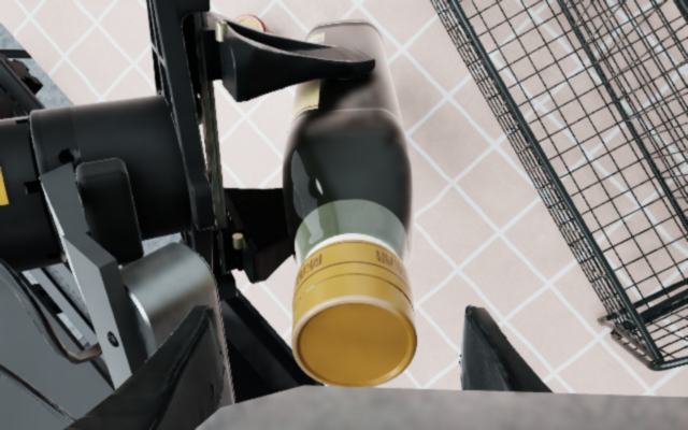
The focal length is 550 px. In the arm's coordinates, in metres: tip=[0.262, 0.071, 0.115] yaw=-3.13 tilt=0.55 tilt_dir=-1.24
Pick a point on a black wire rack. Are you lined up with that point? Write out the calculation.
Black wire rack: at (617, 334)
Going straight down, the gripper lands at: (358, 307)
Gap right in the image: about 0.125 m
Gap up in the image: about -0.042 m
Image right, in the arm's axes = (cos(yaw), sin(yaw)) = (cos(-3.13), sin(-3.13)) = (-1.000, -0.012)
Image up, in the arm's axes = (-sin(yaw), cos(yaw)) = (0.012, -1.000)
Move = gap right * image right + gap up * image up = 0.125 * (-1.000, -0.012) + (-0.042) * (0.012, -1.000) = (-0.126, 0.041) m
New position = tip + move = (0.262, 0.071) + (-0.126, 0.041) = (0.136, 0.112) m
Distance to move = sqrt((-0.126)^2 + 0.041^2) = 0.133 m
Lined up (within 0.02 m)? 0.133 >= 0.02, so no
